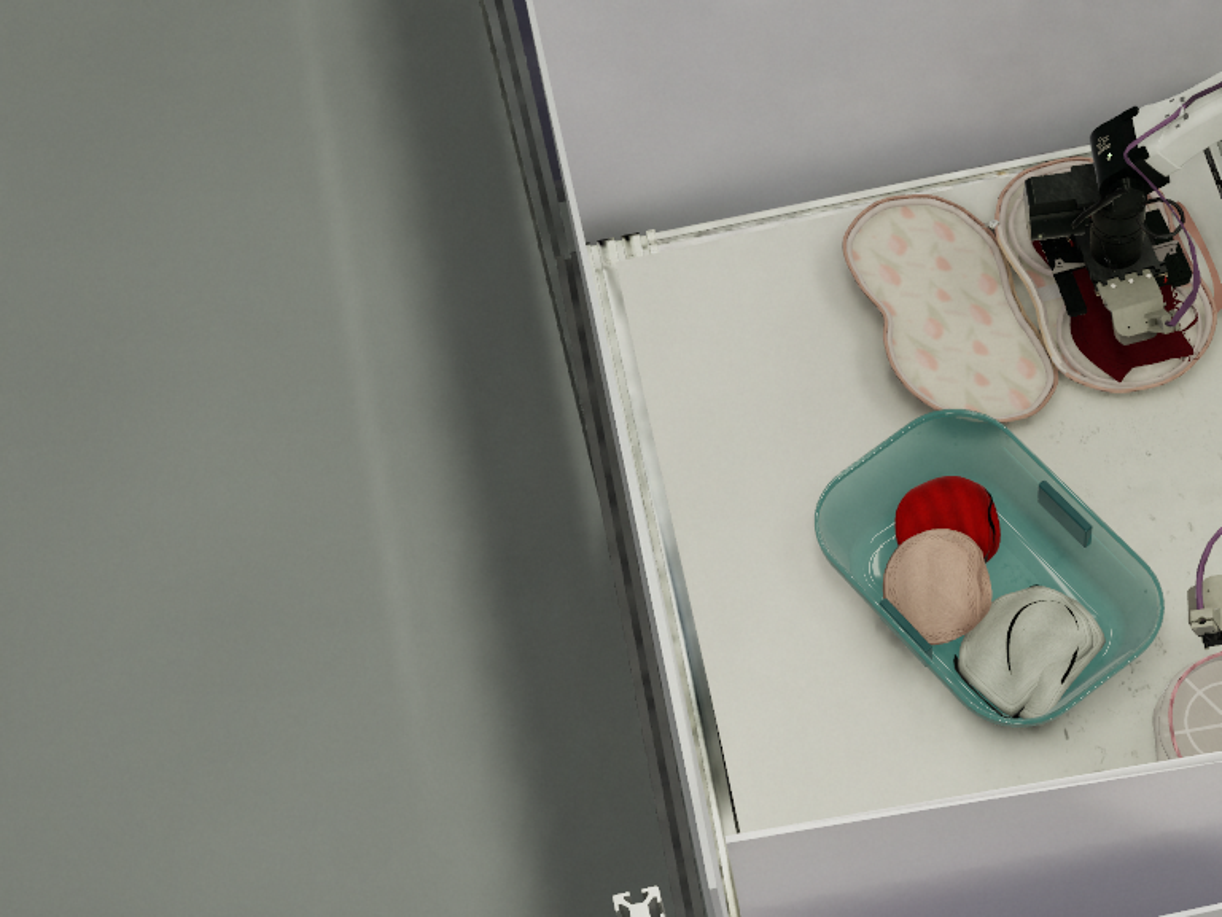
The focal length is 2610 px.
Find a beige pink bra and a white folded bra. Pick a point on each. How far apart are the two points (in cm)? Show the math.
Beige pink bra: pixel (933, 594), depth ≈ 274.4 cm
White folded bra: pixel (1027, 626), depth ≈ 272.4 cm
Offset in the image plane ≈ 10.1 cm
Depth offset = 274.4 - 272.4 = 2.0 cm
Total distance = sqrt(offset in the image plane^2 + depth offset^2) = sqrt(10.1^2 + 2.0^2) = 10.3 cm
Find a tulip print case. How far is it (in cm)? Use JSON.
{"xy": [941, 331], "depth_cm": 293.4}
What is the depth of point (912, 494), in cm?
283.5
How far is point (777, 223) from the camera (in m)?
3.11
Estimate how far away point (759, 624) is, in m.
2.81
